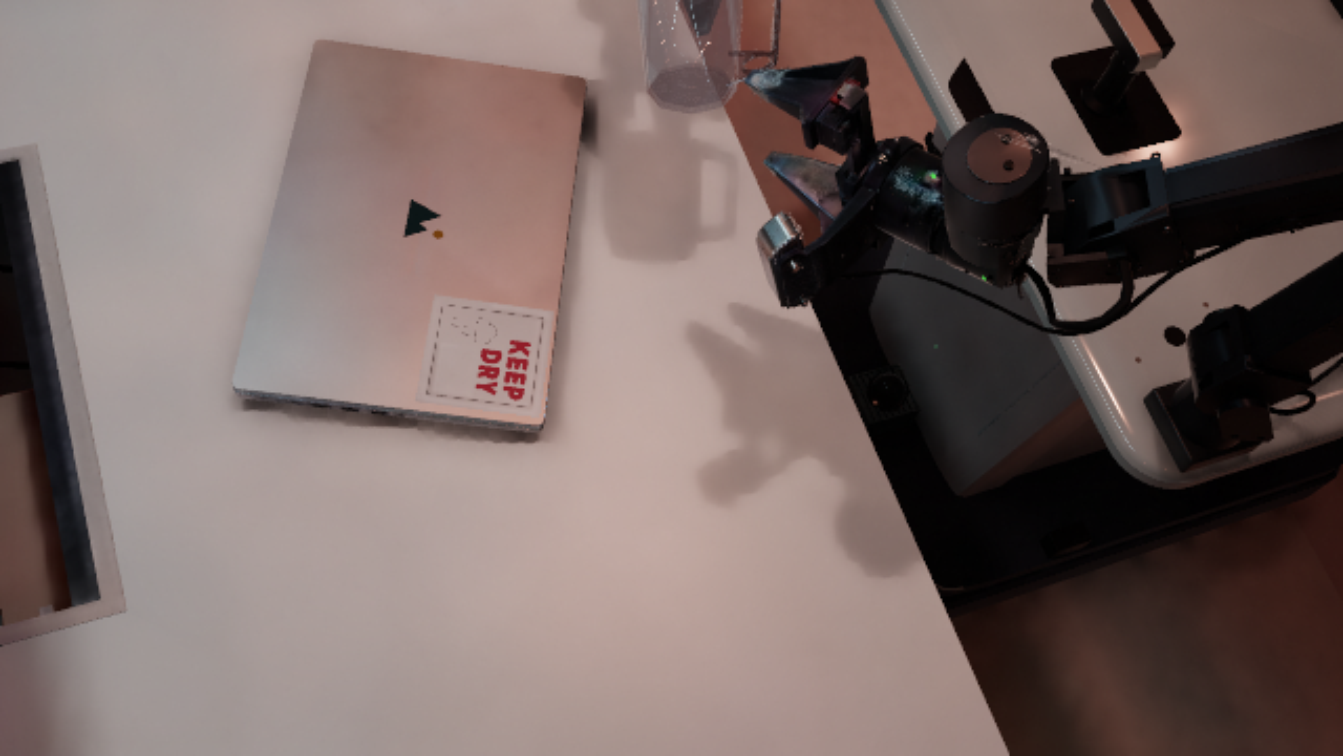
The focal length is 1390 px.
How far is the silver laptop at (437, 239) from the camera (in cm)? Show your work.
True size ≈ 22.5 cm
Edges: (270, 217), (564, 256)
Apparent size = sqrt((564 - 270)^2 + (256 - 217)^2) = 297 px
Distance from the camera = focal length * true size / apparent size = 1390 * 22.5 / 297 = 105.3 cm
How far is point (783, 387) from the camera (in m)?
1.080
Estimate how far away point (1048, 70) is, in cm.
126.4
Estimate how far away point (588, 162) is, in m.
1.149
